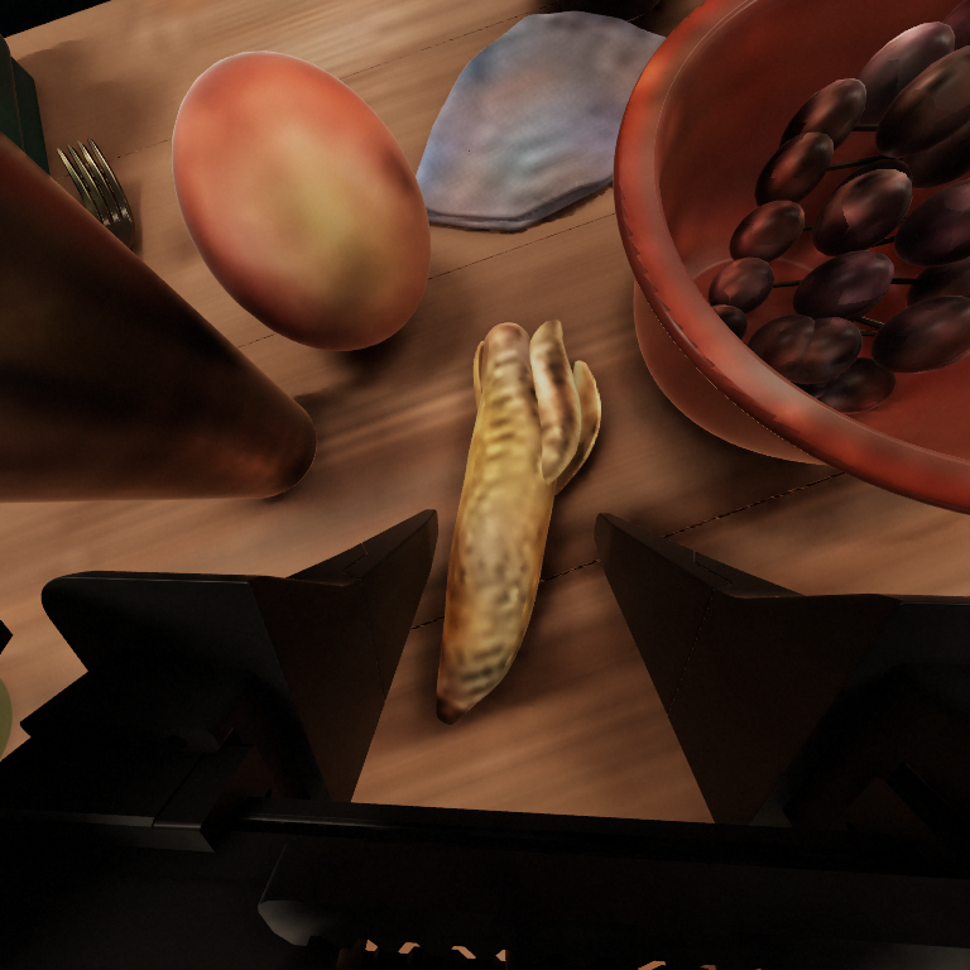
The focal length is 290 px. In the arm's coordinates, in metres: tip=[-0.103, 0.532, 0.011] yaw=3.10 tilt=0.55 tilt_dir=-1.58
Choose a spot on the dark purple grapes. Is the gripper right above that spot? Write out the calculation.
Dark purple grapes: pixel (886, 102)
Going straight down, the gripper lands at: (514, 525)
Error right in the image ≈ 0.105 m
Error up in the image ≈ 0.121 m
Image right, in the arm's axes = (cos(yaw), sin(yaw)) = (cos(3.10), sin(3.10)) = (-0.999, 0.042)
Image up, in the arm's axes = (-sin(yaw), cos(yaw)) = (-0.042, -0.999)
Move = error right × image right + error up × image up = 0.105 × (-0.999, 0.042) + 0.121 × (-0.042, -0.999) = (-0.110, -0.116) m
Target = tip + move = (-0.103, 0.532) + (-0.110, -0.116) = (-0.213, 0.416) m
Distance to move = √((-0.110)² + (-0.116)²) = 0.160 m
Lined up (within 0.02 m)? 0.160 ≥ 0.02, so no
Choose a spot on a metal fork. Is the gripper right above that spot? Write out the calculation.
Metal fork: pixel (97, 197)
Going straight down, the gripper lands at: (514, 525)
Error right in the image ≈ -0.227 m
Error up in the image ≈ 0.175 m
Image right, in the arm's axes = (cos(yaw), sin(yaw)) = (cos(3.10), sin(3.10)) = (-0.999, 0.042)
Image up, in the arm's axes = (-sin(yaw), cos(yaw)) = (-0.042, -0.999)
Move = error right × image right + error up × image up = -0.227 × (-0.999, 0.042) + 0.175 × (-0.042, -0.999) = (0.219, -0.184) m
Target = tip + move = (-0.103, 0.532) + (0.219, -0.184) = (0.116, 0.348) m
Distance to move = √(0.219² + (-0.184)²) = 0.286 m
Lined up (within 0.02 m)? 0.286 ≥ 0.02, so no
